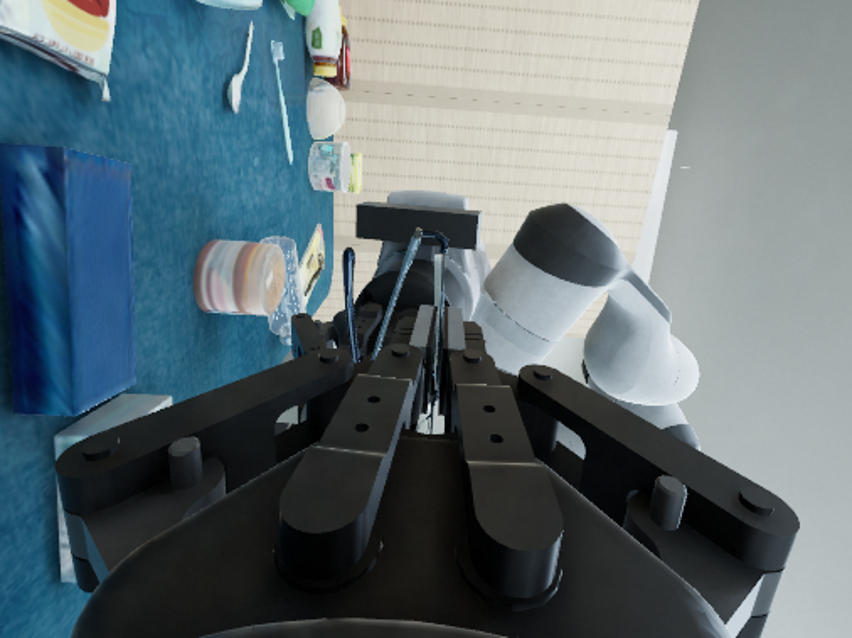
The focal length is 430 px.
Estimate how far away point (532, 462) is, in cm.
7.1
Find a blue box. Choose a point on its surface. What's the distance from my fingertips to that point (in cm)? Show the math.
Where the fingertips would meet: at (438, 338), depth ≈ 15.4 cm
Blue box: at (37, 271), depth ≈ 23.8 cm
Forward = object depth - fingertip depth = 23.8 - 15.4 = 8.4 cm
Right of the fingertips ≈ -22.5 cm
Down from the fingertips ≈ -2.2 cm
Total distance = √(forward² + right² + down²) = √(8.4² + (-22.5)² + (-2.2)²) = 24.1 cm
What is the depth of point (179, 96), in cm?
39.5
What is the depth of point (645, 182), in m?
1.44
